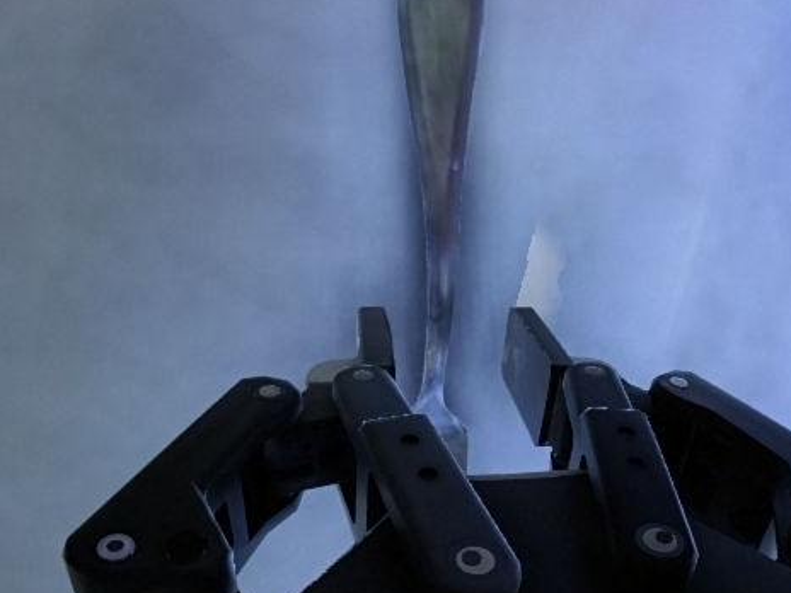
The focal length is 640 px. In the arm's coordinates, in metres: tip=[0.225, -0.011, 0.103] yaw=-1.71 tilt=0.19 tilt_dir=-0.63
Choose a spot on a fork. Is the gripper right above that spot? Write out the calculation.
Fork: pixel (457, 14)
Spot straight below the gripper: (439, 333)
Gap right in the image: about 0.005 m
Gap up in the image: about 0.091 m
Image right, in the arm's axes = (cos(yaw), sin(yaw)) = (cos(-1.71), sin(-1.71)) = (-0.139, -0.990)
Image up, in the arm's axes = (-sin(yaw), cos(yaw)) = (0.990, -0.139)
Move = gap right * image right + gap up * image up = 0.005 * (-0.139, -0.990) + 0.091 * (0.990, -0.139) = (0.089, -0.018) m
Goal = tip + move = (0.225, -0.011) + (0.089, -0.018) = (0.314, -0.029) m
Distance to move = sqrt(0.089^2 + (-0.018)^2) = 0.091 m
Lined up (within 0.02 m)? 0.091 >= 0.02, so no
